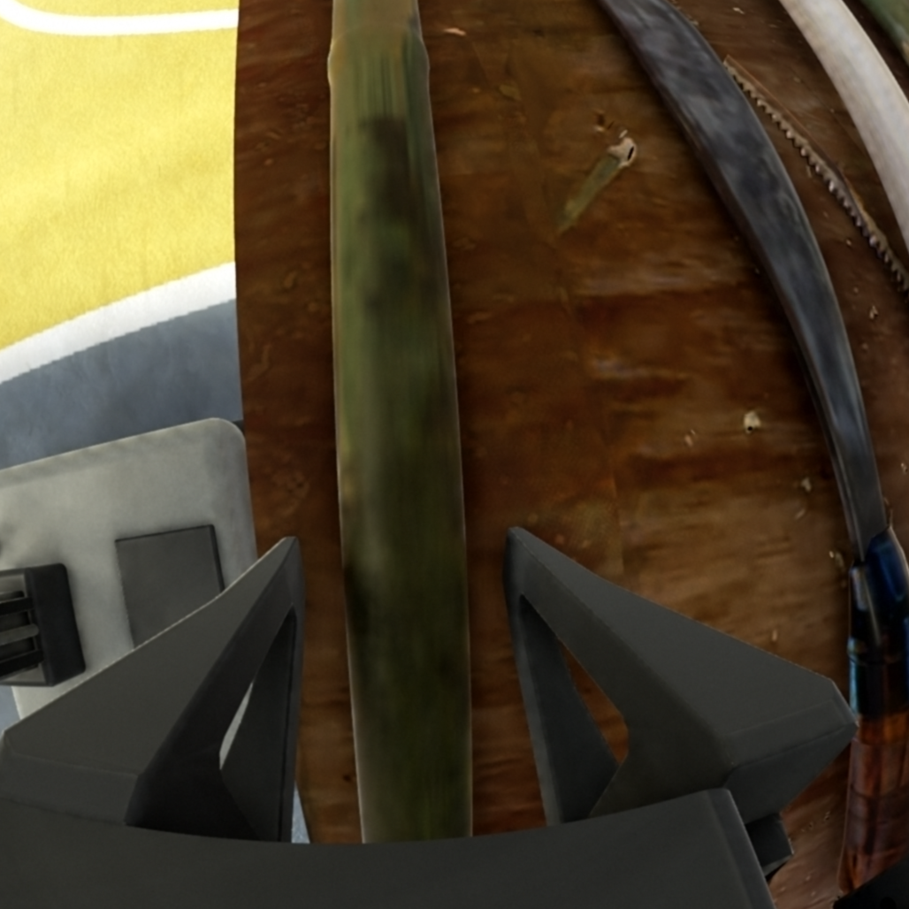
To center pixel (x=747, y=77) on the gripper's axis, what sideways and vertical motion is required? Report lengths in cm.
right: 12.8 and up: 12.8
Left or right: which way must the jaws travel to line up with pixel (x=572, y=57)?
right
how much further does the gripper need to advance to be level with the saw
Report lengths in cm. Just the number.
7.0
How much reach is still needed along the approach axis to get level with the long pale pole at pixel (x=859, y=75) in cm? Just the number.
5.9
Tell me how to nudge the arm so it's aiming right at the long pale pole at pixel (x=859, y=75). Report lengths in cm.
right: 16.0 and up: 13.8
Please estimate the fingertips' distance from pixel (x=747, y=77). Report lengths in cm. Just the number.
20.1
